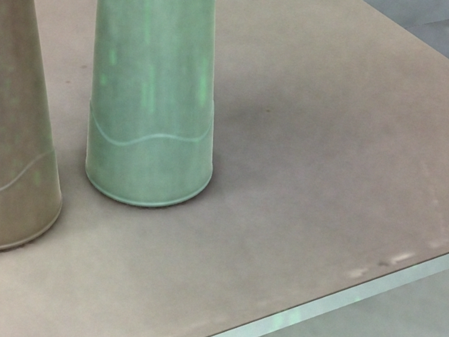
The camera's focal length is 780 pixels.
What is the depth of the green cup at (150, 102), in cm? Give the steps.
Physical span ≈ 8.0 cm
Opposite edges: (89, 101), (214, 104)
Span in pixels = √((214 - 89)² + (104 - 101)²) = 125 px
Depth = focal length · physical span / span in pixels = 780 · 8.0 / 125 = 49.9 cm
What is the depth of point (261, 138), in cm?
58.8
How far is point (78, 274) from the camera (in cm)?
46.8
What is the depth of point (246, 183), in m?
0.545
